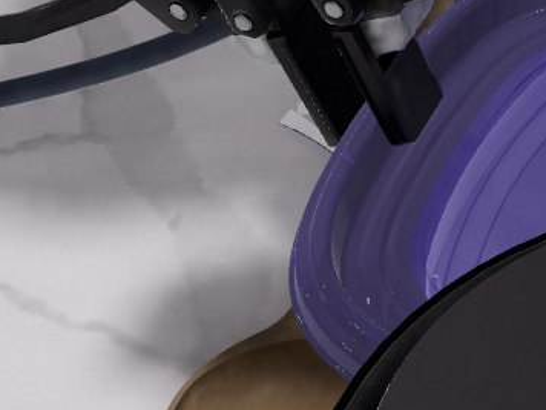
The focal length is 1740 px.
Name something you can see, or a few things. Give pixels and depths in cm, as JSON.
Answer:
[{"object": "dark cable", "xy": [209, 26], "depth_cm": 53.1}]

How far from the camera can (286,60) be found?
0.431 m

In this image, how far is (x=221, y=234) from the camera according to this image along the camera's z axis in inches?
22.05

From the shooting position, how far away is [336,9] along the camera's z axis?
0.406 metres

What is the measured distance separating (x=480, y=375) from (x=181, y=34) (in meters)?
0.386

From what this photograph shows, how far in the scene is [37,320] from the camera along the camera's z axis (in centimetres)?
54.4

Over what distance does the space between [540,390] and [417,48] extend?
0.938 feet

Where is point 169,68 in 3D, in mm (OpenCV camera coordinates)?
(-38, -50, 631)

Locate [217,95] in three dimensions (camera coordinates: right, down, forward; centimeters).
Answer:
(-2.0, -3.8, 61.4)

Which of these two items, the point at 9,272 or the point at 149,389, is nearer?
the point at 149,389

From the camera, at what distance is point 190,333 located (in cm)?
52.9

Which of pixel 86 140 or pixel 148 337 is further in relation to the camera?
pixel 86 140

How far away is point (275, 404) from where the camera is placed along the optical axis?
49.1 centimetres

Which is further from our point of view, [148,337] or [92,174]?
[92,174]

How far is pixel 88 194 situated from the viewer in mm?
586

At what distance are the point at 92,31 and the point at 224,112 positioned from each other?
0.079m

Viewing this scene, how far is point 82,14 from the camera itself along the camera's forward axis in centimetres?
27.4

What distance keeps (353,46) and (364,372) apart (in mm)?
255
